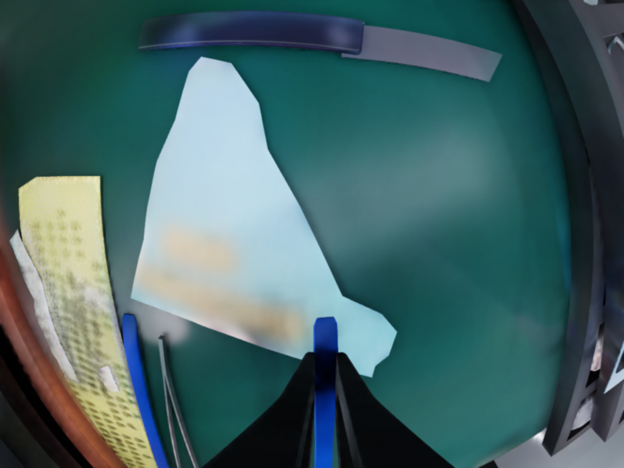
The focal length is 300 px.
| depth reading for the light blue scrap at (x=245, y=248) | 113 mm. |
| range to the blue stick at (x=136, y=362) | 120 mm. |
| nearer of the metal tweezers at (x=166, y=370) and the dark blue knife at (x=301, y=33) | The dark blue knife. |
| the yellow sheet at (x=49, y=264) depth (from camera) | 112 mm. |
| the spot at pixel (x=150, y=332)–the blue stick at (x=136, y=362) distance | 19 mm. |
| the spot at pixel (x=592, y=351) depth value | 117 mm. |
| the spot at pixel (x=393, y=230) camera range | 115 mm. |
| the spot at pixel (x=334, y=323) depth estimate | 99 mm. |
